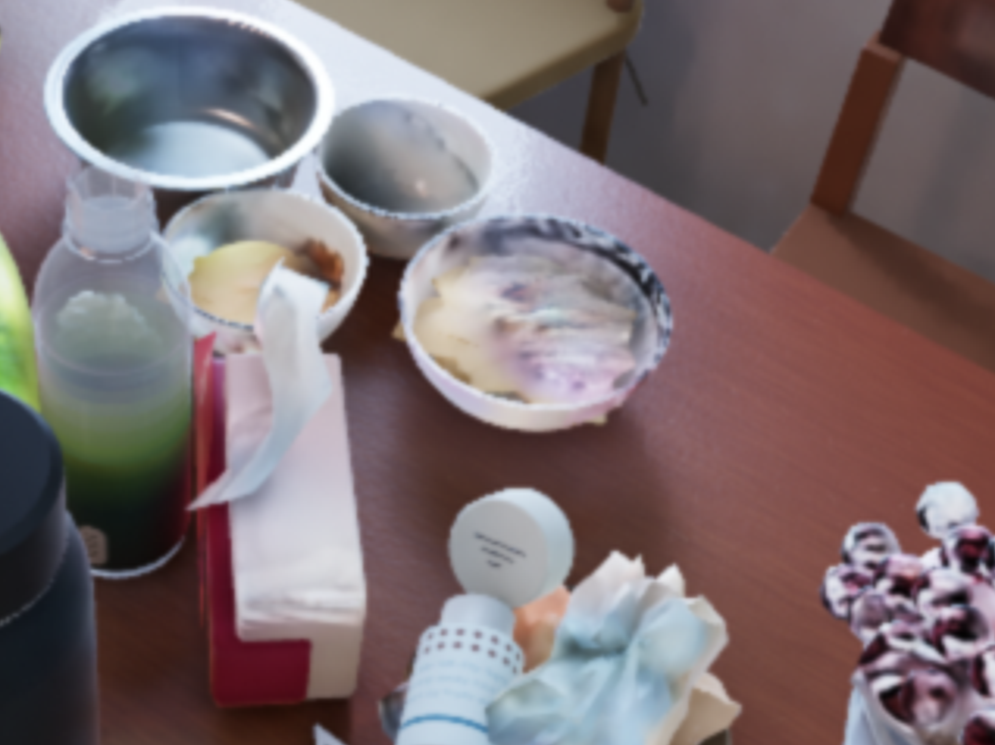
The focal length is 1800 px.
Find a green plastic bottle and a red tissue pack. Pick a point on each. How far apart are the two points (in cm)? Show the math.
Green plastic bottle: pixel (98, 305), depth ≈ 77.0 cm
Red tissue pack: pixel (305, 649), depth ≈ 83.1 cm
Gap in the image plane ≈ 17.8 cm
Depth gap = 83.1 - 77.0 = 6.1 cm
Total distance = √(gap in the image plane² + depth gap²) = √(17.8² + 6.1²) = 18.8 cm
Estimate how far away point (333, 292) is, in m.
1.021
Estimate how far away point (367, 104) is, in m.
1.093
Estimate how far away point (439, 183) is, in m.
1.117
